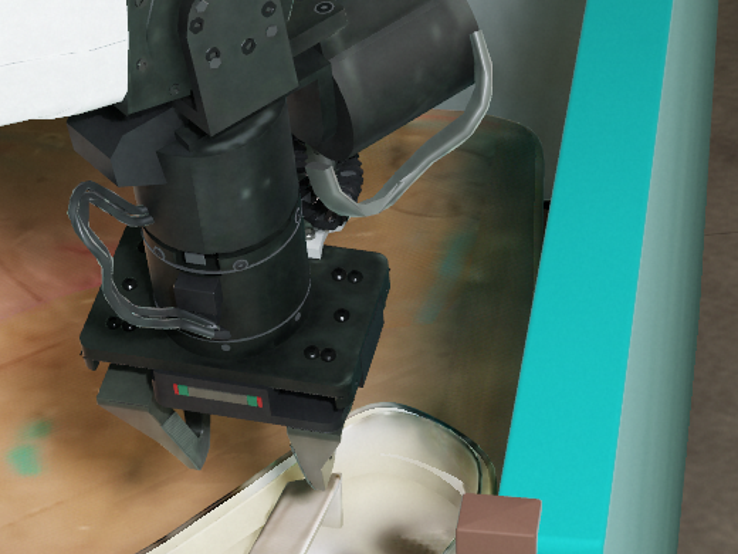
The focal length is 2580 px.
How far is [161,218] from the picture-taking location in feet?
2.869

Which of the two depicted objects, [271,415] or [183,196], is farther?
[271,415]

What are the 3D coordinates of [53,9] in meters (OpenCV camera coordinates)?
(-0.095, -0.080, 0.774)

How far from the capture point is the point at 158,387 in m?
0.935

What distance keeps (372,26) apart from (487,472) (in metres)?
0.276

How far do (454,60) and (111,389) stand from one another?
0.181m

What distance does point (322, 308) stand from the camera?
935 mm

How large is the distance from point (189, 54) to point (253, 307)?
128 mm

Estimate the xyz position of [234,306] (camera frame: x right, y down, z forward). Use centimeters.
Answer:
(-4.7, 1.0, 90.1)

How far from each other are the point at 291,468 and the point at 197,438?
0.110 meters

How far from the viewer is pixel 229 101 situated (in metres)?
0.823

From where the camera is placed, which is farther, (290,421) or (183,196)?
(290,421)

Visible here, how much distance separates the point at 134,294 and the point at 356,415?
0.200 m

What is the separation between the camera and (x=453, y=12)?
0.888 metres

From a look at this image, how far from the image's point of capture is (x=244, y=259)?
0.885 meters

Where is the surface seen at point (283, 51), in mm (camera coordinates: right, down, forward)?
(-28, -72, 826)

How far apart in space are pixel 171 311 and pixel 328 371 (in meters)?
0.064

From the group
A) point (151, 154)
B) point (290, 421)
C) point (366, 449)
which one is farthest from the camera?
point (366, 449)

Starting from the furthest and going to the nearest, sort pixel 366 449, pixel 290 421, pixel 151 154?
pixel 366 449 > pixel 290 421 > pixel 151 154

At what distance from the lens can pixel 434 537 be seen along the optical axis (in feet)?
3.596

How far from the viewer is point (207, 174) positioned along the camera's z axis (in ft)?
2.791

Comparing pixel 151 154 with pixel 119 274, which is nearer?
pixel 151 154

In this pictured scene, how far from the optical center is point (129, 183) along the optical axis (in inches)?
33.39
